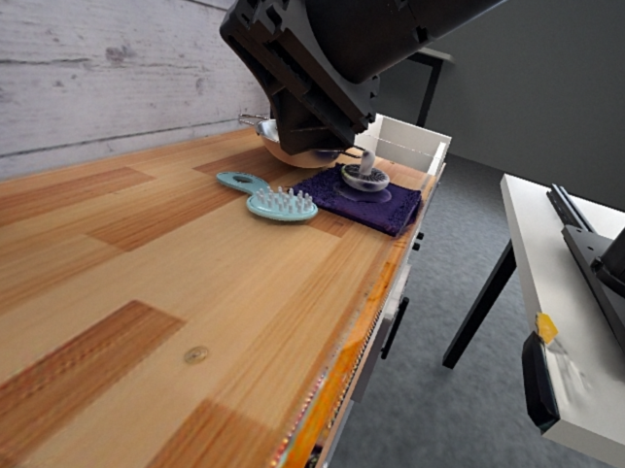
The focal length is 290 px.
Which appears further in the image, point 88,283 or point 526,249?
point 526,249

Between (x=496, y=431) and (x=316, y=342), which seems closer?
(x=316, y=342)

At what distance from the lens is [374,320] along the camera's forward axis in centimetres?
12.7

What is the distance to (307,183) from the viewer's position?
27.9 centimetres

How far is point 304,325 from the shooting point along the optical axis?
0.156m

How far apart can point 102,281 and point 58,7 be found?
18.1cm

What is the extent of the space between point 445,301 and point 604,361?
0.824m

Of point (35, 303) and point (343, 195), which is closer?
point (35, 303)

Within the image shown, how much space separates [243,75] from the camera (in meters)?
0.383

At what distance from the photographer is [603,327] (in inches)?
6.91

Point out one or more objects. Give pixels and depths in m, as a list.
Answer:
- round knobbed disc (351, 172): 0.277 m
- light blue hairbrush (296, 209): 0.233 m

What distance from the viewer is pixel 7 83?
0.230m

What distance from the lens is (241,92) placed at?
39.1 cm

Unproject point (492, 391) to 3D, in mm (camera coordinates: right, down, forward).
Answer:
(476, 411, 647)

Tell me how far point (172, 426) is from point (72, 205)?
169 mm

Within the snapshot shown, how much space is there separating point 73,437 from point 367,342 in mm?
99

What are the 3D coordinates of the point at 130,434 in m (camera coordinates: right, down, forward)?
(-0.056, 0.068, 0.117)

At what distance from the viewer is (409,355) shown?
2.415ft
